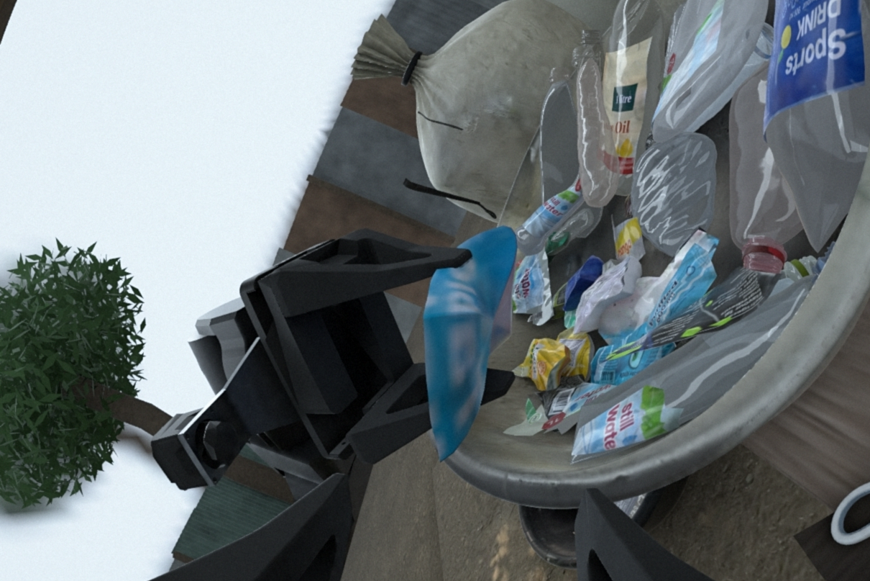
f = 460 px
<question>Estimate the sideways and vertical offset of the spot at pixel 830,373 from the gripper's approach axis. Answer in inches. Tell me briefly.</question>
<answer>Move 8.5 inches to the right and 1.4 inches down.</answer>
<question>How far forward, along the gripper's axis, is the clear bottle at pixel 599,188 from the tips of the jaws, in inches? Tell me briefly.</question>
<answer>15.8 inches more.</answer>
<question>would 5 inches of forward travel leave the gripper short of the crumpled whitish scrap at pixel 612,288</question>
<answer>yep</answer>
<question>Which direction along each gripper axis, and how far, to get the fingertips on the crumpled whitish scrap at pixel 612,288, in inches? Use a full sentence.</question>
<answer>It's 4.7 inches to the right, 1.9 inches down and 11.5 inches forward.</answer>
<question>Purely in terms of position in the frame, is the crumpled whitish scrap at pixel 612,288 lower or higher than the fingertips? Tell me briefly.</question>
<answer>In the frame, the crumpled whitish scrap at pixel 612,288 appears higher than the fingertips.</answer>
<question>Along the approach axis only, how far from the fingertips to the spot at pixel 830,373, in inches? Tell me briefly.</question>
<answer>Close to 4.4 inches.</answer>
